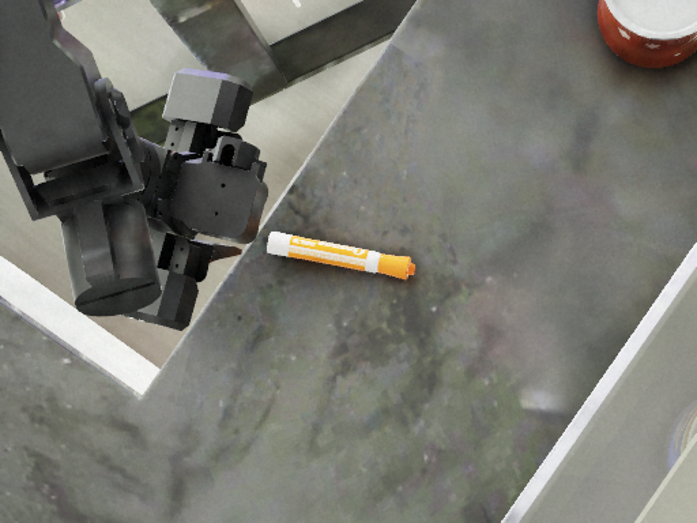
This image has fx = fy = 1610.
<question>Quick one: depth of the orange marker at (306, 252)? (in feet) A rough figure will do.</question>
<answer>4 feet</answer>
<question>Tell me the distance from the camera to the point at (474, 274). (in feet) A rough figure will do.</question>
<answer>4 feet</answer>
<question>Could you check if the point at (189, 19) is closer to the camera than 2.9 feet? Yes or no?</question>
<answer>No</answer>
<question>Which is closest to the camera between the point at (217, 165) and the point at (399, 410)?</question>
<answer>The point at (217, 165)</answer>
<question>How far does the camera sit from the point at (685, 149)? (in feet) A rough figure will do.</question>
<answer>4 feet</answer>
